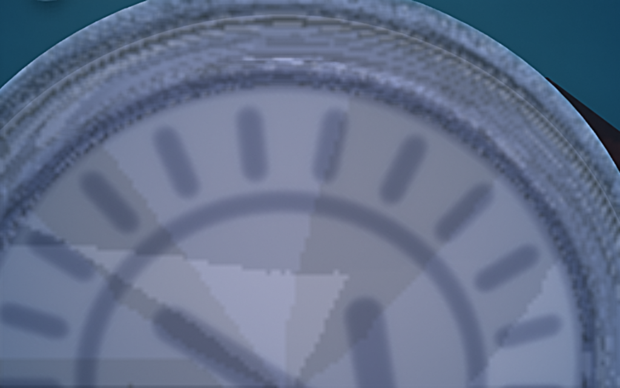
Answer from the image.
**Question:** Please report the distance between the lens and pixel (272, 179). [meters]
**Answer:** 0.033 m

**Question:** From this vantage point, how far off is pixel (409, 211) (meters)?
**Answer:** 0.033 m

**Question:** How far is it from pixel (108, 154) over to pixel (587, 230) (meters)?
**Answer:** 0.026 m

